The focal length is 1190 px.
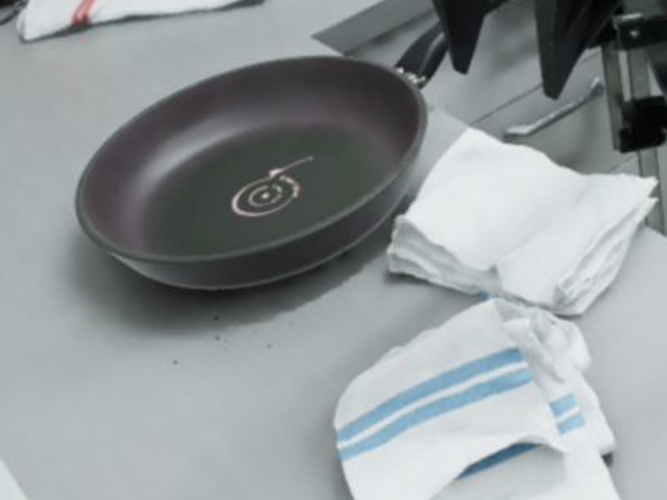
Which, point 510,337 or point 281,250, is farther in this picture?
point 281,250

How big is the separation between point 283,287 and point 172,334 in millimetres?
94

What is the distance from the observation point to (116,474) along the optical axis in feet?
2.78

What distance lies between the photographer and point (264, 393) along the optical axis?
0.87 meters

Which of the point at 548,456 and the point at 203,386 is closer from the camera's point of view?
the point at 548,456

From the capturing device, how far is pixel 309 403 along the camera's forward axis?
853mm

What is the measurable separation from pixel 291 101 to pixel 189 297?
26.6 cm

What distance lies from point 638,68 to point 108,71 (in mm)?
628

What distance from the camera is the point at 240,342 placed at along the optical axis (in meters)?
0.93

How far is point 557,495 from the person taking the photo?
0.71m

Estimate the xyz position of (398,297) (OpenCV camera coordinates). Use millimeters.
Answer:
(51, 37, 920)

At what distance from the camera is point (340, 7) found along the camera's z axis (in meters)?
1.36

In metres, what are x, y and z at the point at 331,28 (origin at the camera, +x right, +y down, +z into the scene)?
(-0.002, -0.247, 1.333)

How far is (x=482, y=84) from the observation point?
1.52m

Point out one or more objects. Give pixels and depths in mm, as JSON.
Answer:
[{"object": "crumpled white towel", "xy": [507, 418], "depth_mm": 746}, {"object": "dark frying pan", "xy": [238, 192], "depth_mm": 1089}]

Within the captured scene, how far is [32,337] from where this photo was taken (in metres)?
1.00

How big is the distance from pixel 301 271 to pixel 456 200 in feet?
0.45
